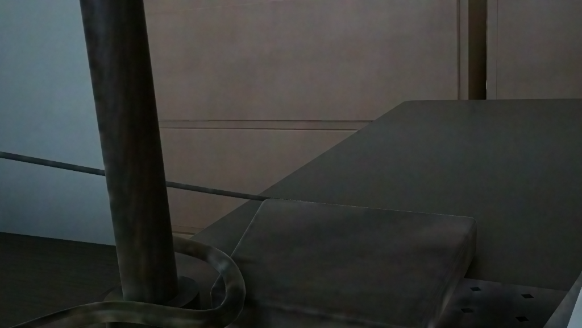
- Tell me how far into the scene the point at x=511, y=12 sits, measured from the camera.
- 104.9 cm from the camera.
- Which one is less deep in the scene, the point at x=128, y=87 or the point at x=489, y=232?
- The point at x=128, y=87 is closest.
- How far back from the lens is the point at x=193, y=304?
- 31.0 cm.
